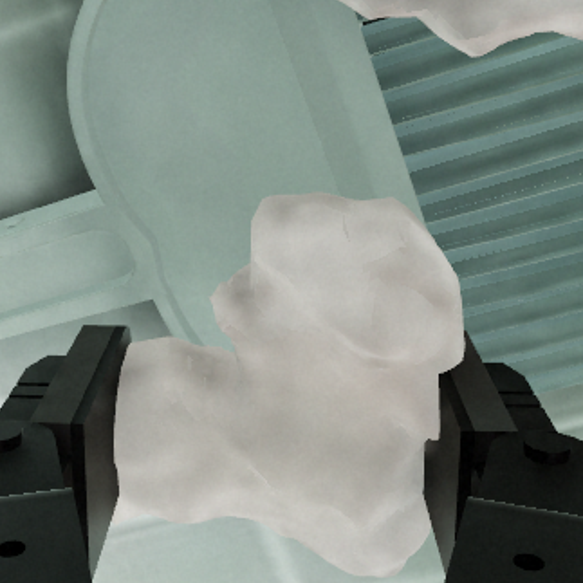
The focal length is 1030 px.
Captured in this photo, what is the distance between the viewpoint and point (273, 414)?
144 mm

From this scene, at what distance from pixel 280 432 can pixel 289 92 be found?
0.206 feet

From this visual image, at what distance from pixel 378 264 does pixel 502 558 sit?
0.05 m

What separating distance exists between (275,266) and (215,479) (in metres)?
0.03

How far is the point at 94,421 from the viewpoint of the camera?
0.423ft

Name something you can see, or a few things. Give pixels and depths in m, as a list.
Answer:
- crumpled tissue (311, 426): 0.143 m

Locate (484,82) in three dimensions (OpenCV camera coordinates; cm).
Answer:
(3.2, -3.5, 17.3)

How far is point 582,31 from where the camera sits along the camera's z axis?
0.470 ft

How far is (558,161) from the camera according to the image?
0.18 m

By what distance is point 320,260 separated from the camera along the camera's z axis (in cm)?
13.3

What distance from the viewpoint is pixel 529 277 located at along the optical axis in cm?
19.5

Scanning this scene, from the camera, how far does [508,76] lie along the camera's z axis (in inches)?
6.79

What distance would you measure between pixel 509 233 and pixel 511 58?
0.03 m

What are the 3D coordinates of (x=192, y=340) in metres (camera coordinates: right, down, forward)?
(-0.020, 0.009, 0.202)

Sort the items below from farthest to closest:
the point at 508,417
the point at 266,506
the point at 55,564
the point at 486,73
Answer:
1. the point at 486,73
2. the point at 266,506
3. the point at 508,417
4. the point at 55,564

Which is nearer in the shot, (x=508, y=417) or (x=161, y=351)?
(x=508, y=417)

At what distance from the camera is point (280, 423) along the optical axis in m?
0.14

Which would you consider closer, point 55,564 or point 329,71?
point 55,564
